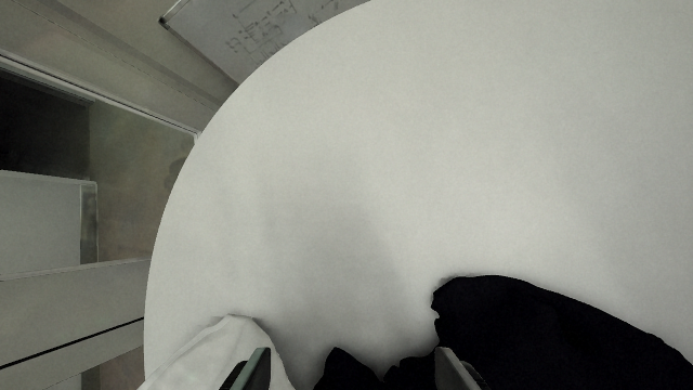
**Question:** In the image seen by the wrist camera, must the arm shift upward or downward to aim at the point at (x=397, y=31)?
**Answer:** up

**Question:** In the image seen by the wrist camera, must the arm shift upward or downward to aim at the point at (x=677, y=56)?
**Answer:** up

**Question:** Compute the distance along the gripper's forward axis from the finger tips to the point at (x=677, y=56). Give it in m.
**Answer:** 0.059 m

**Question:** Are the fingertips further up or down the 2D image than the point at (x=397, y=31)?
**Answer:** down

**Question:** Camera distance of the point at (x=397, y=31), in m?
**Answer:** 0.281 m

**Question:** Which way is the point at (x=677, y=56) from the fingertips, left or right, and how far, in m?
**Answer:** 0.302 m right

